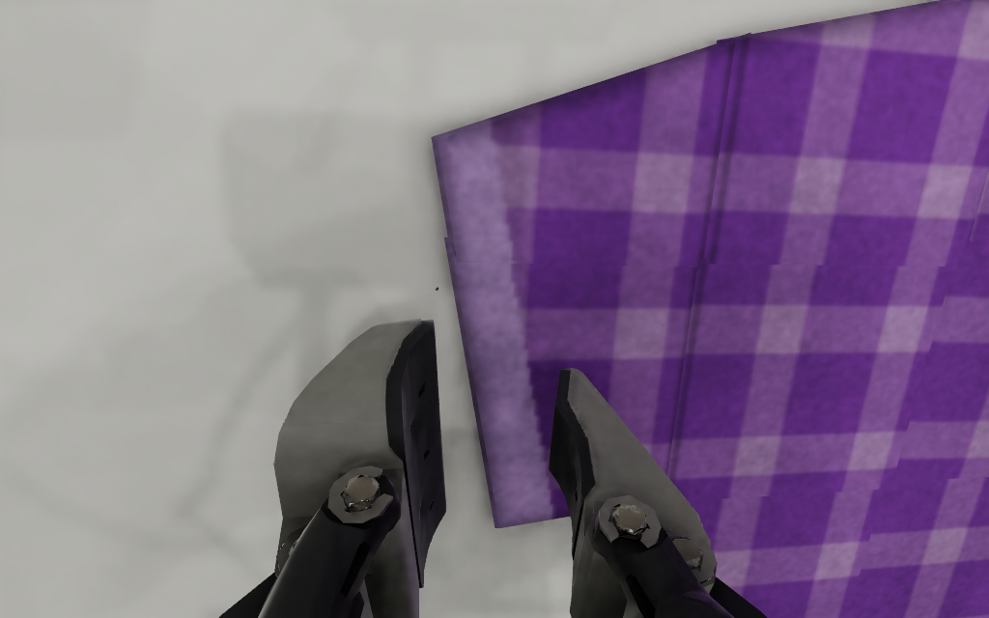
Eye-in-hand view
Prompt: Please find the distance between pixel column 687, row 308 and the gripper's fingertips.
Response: 5.5 cm

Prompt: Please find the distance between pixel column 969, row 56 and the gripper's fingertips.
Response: 14.7 cm

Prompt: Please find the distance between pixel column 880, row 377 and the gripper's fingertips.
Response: 11.9 cm

